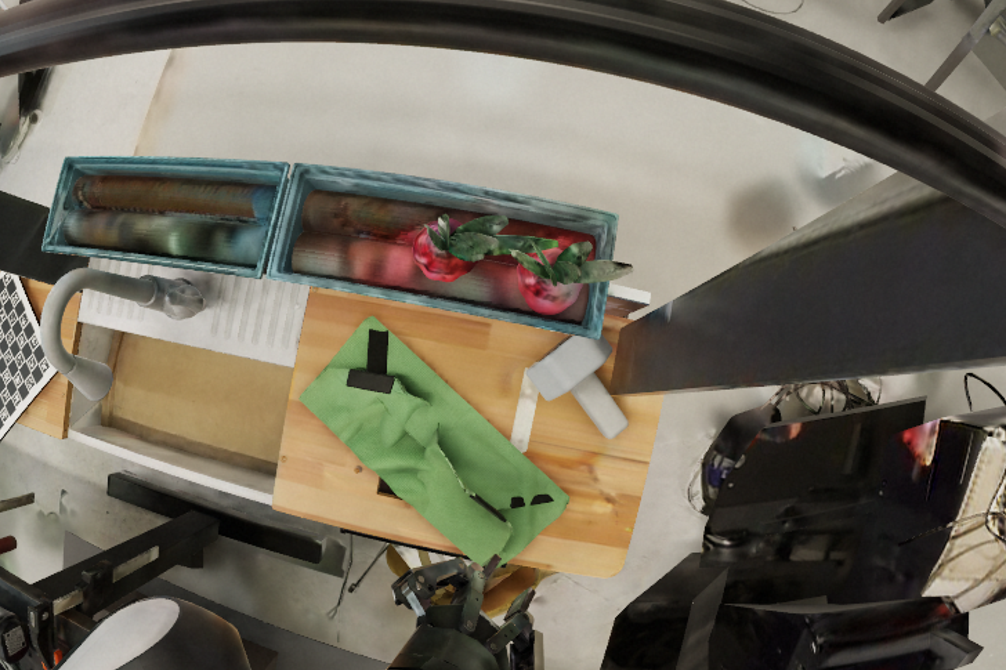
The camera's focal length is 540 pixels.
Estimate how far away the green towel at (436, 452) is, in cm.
57.8
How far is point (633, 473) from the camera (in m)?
0.549
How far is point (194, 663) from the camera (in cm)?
21.4
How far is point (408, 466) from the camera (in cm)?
55.1
